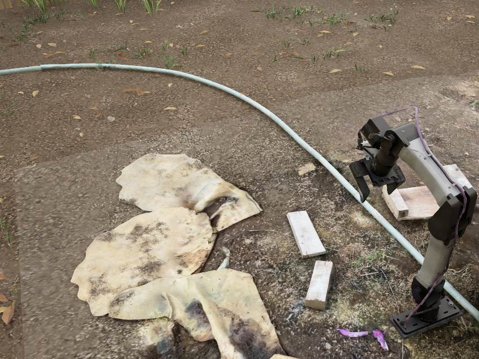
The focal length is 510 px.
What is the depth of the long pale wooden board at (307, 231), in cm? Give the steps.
Actual size ≈ 8.7 cm
Edge pixels: (294, 237), (315, 229)
Size in pixels = √((315 - 294)² + (237 - 229)²) = 22 px
Depth = focal length · actual size / size in pixels = 510 · 8.7 / 22 = 201.7 cm
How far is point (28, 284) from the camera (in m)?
1.75
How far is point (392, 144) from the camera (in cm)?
127.9
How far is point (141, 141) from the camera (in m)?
2.44
